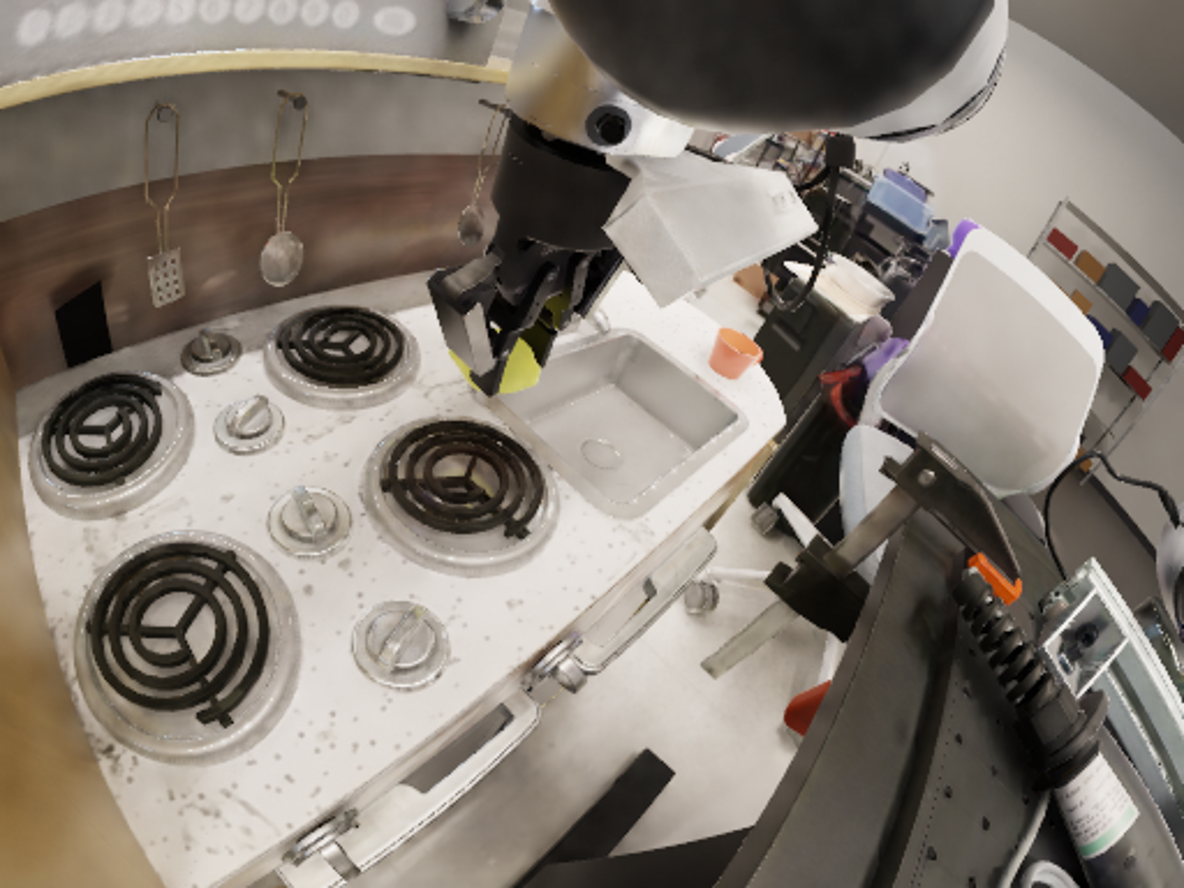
What's nearer the camera in this picture, the hanging spatula near column 153, row 285 or the orange mug near column 729, row 352?
The hanging spatula is closest.
Width of the orange mug near column 729, row 352 please. Report lengths in inches. Round it.
Something like 2 inches.
Quick check: how far is the hanging spatula near column 153, row 285 from the stove knob near column 405, row 639 in inches? Round it.
11 inches or so.
What's the distance to the stove knob near column 405, row 639 from the camera position in inches? Round it.
That's 9 inches.
